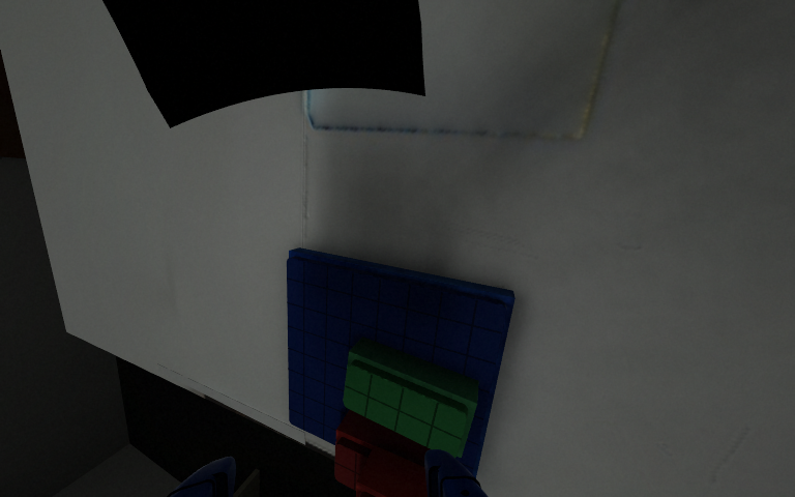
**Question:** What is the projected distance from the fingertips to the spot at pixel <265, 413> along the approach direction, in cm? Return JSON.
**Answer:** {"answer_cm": 14.2}

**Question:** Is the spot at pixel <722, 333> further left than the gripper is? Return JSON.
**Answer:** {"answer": false}

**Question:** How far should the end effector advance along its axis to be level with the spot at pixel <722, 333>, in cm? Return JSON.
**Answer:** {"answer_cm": 3.2}

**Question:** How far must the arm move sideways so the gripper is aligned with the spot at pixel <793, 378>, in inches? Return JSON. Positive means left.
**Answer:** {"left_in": -6.0}

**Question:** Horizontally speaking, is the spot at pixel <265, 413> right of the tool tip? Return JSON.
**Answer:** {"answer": false}

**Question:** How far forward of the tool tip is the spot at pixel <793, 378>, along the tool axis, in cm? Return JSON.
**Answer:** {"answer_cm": 2.8}

